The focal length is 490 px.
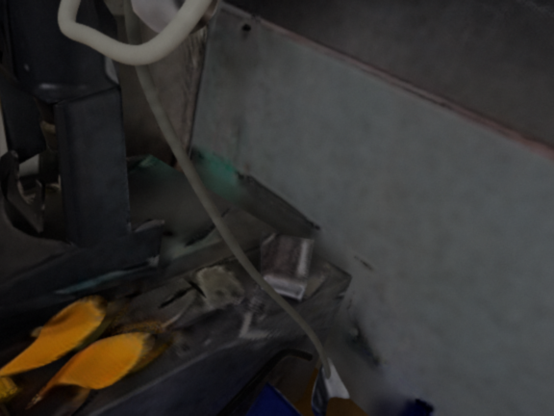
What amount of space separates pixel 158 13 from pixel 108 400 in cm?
16.9

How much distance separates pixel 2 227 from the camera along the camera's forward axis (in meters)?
0.24

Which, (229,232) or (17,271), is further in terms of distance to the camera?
(17,271)

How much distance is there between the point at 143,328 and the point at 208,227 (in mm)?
106

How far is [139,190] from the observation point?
0.35m

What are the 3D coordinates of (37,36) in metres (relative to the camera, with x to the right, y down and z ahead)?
(-0.092, -0.065, 0.186)

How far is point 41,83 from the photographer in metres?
0.20

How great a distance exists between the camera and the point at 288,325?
289mm

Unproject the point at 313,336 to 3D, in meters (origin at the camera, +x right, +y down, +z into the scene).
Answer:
(0.017, 0.063, 0.243)

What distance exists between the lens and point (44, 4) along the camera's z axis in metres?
0.18

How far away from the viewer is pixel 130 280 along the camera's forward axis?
0.27 metres

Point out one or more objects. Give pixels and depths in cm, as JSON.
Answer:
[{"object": "yellow handled pliers", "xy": [139, 322], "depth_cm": 23.8}]

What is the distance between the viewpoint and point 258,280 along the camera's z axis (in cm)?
19.9

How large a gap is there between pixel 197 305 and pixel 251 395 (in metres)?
0.09

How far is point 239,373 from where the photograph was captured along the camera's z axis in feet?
0.90

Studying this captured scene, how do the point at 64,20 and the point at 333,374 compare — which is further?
the point at 333,374

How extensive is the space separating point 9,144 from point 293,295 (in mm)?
175

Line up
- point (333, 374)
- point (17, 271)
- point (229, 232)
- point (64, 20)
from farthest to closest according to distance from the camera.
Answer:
1. point (333, 374)
2. point (17, 271)
3. point (229, 232)
4. point (64, 20)
